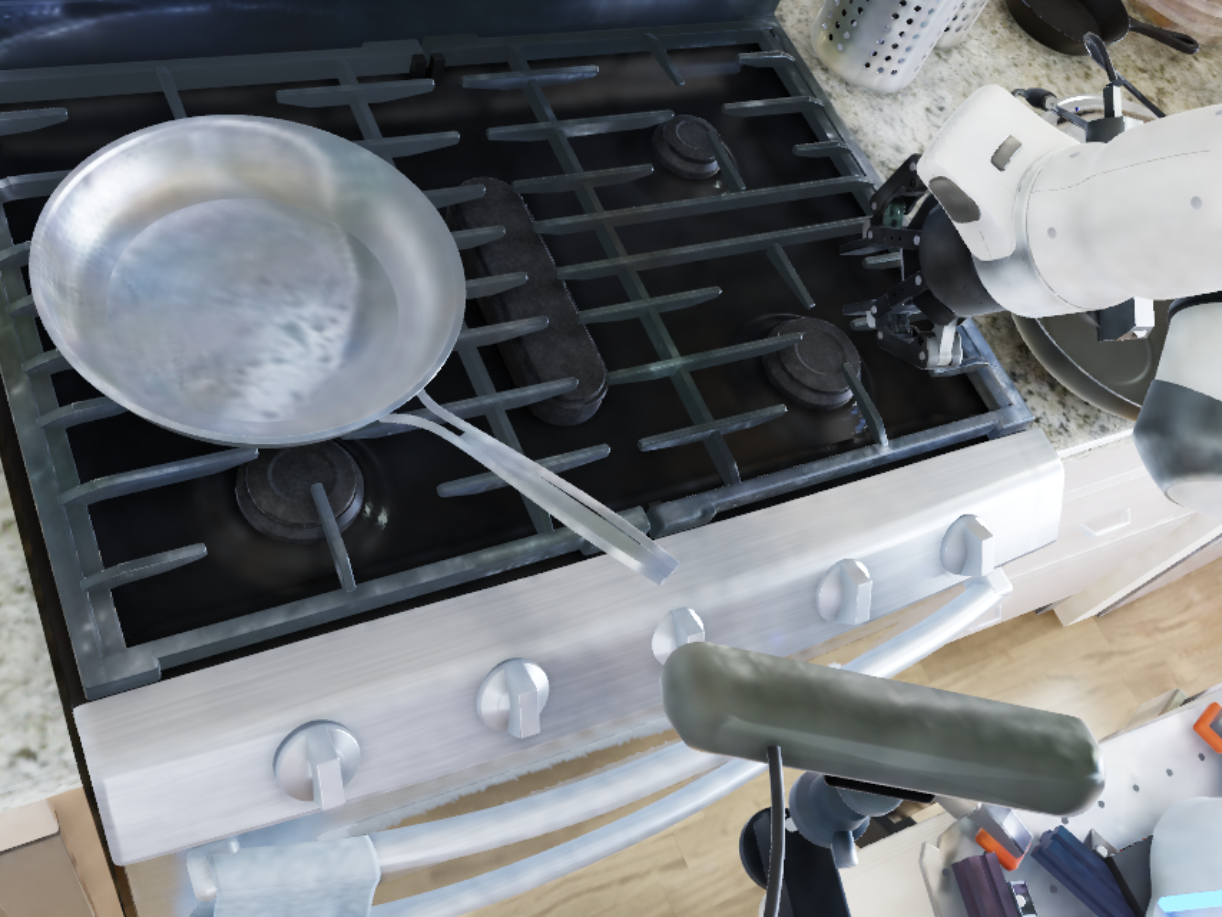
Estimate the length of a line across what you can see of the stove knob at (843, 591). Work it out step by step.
Physical size ≈ 4.9 cm
Edges: (841, 623), (846, 559)
Size in the image = √((846 - 841)² + (623 - 559)²) = 64 px
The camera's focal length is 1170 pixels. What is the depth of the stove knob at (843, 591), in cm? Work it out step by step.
Depth = focal length × physical size / size in the image = 1170 × 4.9 / 64 = 89.6 cm
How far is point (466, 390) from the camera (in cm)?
89.6
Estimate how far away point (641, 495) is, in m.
0.892
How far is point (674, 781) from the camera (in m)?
0.837
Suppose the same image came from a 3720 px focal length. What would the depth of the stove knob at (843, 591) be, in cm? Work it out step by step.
Depth = focal length × physical size / size in the image = 3720 × 4.9 / 64 = 284.8 cm
